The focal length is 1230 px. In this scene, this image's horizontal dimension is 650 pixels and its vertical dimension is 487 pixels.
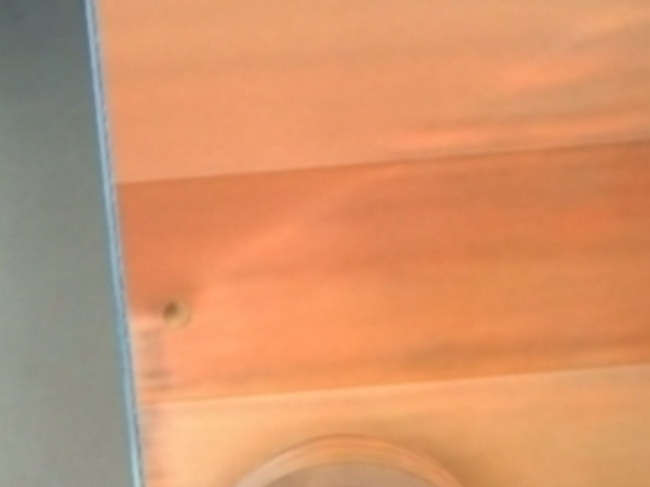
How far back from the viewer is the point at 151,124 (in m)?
0.17

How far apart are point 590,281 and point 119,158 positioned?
6.6 centimetres

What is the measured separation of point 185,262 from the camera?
6.55 inches

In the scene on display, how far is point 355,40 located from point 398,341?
0.134 feet

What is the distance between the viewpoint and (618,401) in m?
0.17

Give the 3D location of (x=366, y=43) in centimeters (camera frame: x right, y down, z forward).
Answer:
(0.5, -2.6, 16.4)

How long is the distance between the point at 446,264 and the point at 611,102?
3.1 cm

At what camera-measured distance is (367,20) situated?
164 mm

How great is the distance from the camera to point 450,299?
16.7 cm

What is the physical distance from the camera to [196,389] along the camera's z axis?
0.17 m

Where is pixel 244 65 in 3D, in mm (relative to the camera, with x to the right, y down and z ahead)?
(-11, -24, 164)

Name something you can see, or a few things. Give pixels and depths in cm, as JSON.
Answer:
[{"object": "wooden ring", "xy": [378, 462], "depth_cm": 15.3}]

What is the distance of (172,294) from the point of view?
167mm

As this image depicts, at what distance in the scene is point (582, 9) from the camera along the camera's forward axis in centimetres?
16.4

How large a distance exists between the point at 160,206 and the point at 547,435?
61 mm
